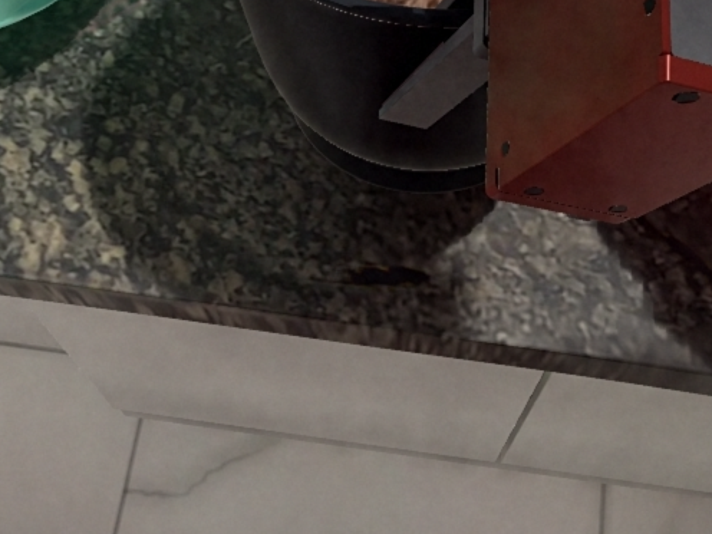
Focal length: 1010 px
From the camera, the surface at x=240, y=404 is more distant than the surface at x=589, y=269 by 57.5 cm.
From where the picture was taken, the surface at x=422, y=220 is about 53.7 cm away.
The distance from the surface at x=240, y=404 to the surface at x=609, y=267 is 64.7 cm.
The surface at x=648, y=106 appears at a camera distance of 21.4 cm.
The distance between the lens and the surface at x=365, y=317 is 51.5 cm.
The camera is separated from the surface at x=208, y=303 by 51.8 cm.
